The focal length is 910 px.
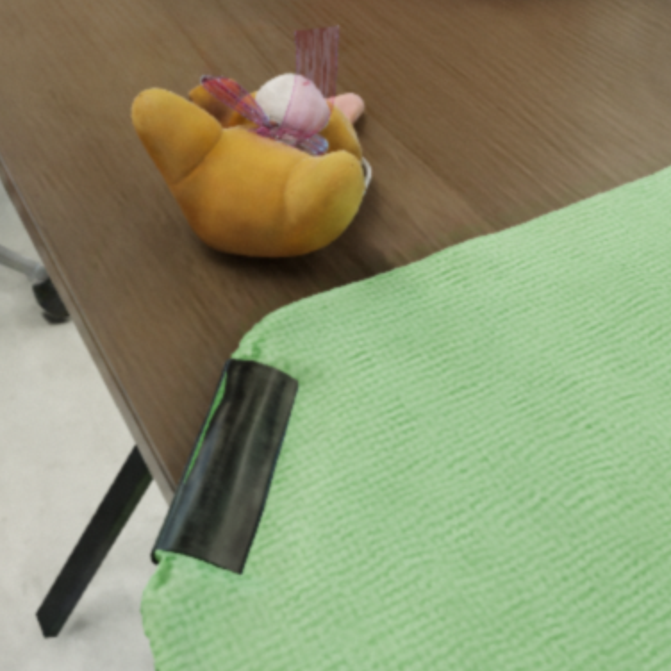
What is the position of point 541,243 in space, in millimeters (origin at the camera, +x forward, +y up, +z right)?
(235, 24, 53)

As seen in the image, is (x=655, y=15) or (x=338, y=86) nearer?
(x=338, y=86)

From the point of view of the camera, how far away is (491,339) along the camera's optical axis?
21.0 cm

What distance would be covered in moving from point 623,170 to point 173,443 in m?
0.153

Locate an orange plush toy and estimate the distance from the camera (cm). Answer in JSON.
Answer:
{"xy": [266, 193], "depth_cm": 21.3}

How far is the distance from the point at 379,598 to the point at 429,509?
0.072ft

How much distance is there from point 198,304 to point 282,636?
90mm

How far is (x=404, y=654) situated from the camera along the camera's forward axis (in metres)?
0.157

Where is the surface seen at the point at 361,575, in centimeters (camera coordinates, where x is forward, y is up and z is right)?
(16.7, -4.4, 0.5)

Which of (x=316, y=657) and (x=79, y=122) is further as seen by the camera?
(x=79, y=122)

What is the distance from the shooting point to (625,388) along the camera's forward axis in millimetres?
201

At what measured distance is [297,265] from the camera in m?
0.231

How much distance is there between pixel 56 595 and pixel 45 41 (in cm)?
69.0

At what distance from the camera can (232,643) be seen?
0.516 feet

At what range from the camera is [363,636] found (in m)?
0.159

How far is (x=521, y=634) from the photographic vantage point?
0.527ft

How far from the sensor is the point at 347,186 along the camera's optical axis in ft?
0.667

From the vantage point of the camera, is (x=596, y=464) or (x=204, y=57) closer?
(x=596, y=464)
